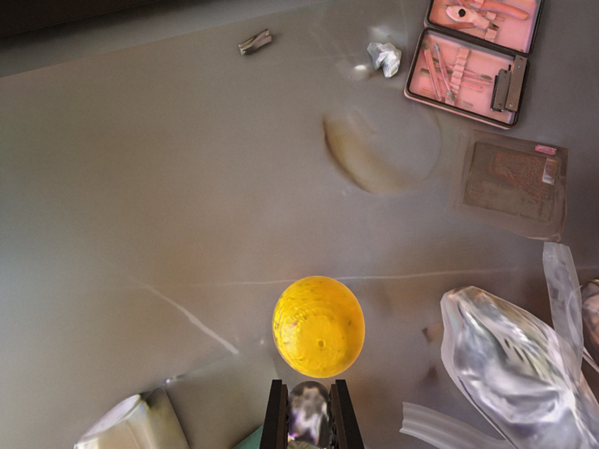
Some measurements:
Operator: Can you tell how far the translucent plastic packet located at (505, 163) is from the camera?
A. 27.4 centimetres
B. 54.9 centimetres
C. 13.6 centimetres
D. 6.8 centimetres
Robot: A. 27.4 centimetres
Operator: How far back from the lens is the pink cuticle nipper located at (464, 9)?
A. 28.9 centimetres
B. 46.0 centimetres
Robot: A. 28.9 centimetres
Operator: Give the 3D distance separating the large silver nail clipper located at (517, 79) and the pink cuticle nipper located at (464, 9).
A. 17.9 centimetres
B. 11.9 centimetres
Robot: B. 11.9 centimetres
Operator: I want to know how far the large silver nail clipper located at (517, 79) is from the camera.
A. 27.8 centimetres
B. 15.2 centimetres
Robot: A. 27.8 centimetres
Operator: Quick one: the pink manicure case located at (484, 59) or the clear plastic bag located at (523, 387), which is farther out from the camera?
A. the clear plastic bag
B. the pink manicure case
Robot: B. the pink manicure case
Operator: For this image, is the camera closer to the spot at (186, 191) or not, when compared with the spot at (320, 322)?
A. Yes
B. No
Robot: B. No
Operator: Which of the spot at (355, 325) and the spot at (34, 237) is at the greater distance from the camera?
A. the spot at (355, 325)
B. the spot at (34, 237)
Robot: B. the spot at (34, 237)
